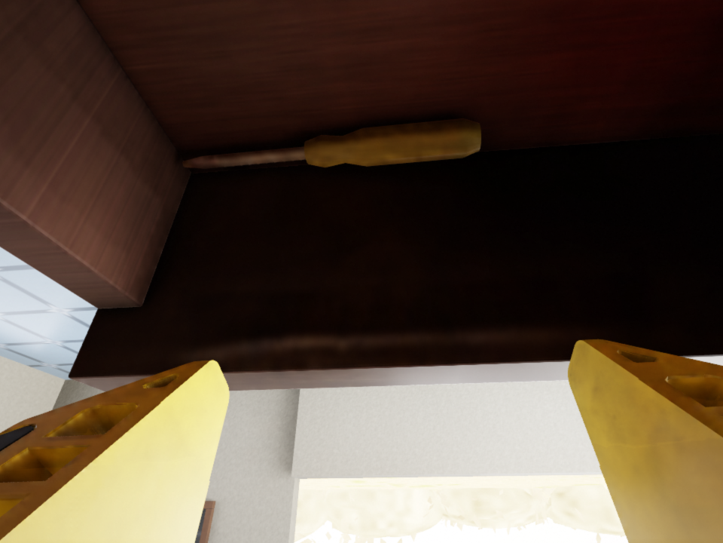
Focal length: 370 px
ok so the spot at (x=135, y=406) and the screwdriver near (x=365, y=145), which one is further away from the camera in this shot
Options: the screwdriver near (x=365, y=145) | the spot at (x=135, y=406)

the screwdriver near (x=365, y=145)

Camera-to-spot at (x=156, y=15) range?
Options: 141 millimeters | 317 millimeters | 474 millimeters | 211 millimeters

141 millimeters

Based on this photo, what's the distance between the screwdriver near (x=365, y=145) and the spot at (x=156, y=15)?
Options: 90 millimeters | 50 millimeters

90 millimeters

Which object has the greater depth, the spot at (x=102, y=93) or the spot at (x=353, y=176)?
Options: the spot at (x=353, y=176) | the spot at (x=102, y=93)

the spot at (x=353, y=176)

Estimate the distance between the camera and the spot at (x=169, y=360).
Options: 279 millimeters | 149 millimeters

149 millimeters

